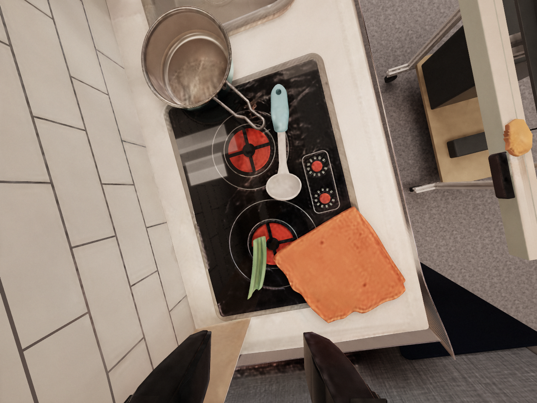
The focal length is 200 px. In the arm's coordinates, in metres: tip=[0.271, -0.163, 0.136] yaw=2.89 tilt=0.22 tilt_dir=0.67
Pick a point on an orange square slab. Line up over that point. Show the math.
Orange square slab: pixel (344, 262)
Where the gripper would land: (277, 264)
Gap right in the image ≈ 0.074 m
Gap up in the image ≈ 0.009 m
Image right, in the arm's axes = (cos(yaw), sin(yaw)) = (cos(2.89), sin(2.89)) = (-0.969, 0.249)
Image up, in the arm's axes = (-sin(yaw), cos(yaw)) = (-0.249, -0.969)
Move = gap right × image right + gap up × image up = 0.074 × (-0.969, 0.249) + 0.009 × (-0.249, -0.969) = (-0.074, 0.010) m
Target = tip + move = (0.271, -0.163) + (-0.074, 0.010) = (0.197, -0.153) m
Length of the move = √((-0.074)² + 0.010²) = 0.075 m
Lined up before the move (within 0.02 m)? 0.075 ≥ 0.02, so no
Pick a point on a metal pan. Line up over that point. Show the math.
Metal pan: pixel (183, 35)
Where the gripper would land: (277, 264)
Gap right in the image ≈ -0.108 m
Gap up in the image ≈ 0.264 m
Image right, in the arm's axes = (cos(yaw), sin(yaw)) = (cos(2.89), sin(2.89)) = (-0.969, 0.249)
Image up, in the arm's axes = (-sin(yaw), cos(yaw)) = (-0.249, -0.969)
Move = gap right × image right + gap up × image up = -0.108 × (-0.969, 0.249) + 0.264 × (-0.249, -0.969) = (0.039, -0.283) m
Target = tip + move = (0.271, -0.163) + (0.039, -0.283) = (0.310, -0.446) m
Length of the move = √(0.039² + (-0.283)²) = 0.286 m
Lined up before the move (within 0.02 m)? 0.286 ≥ 0.02, so no
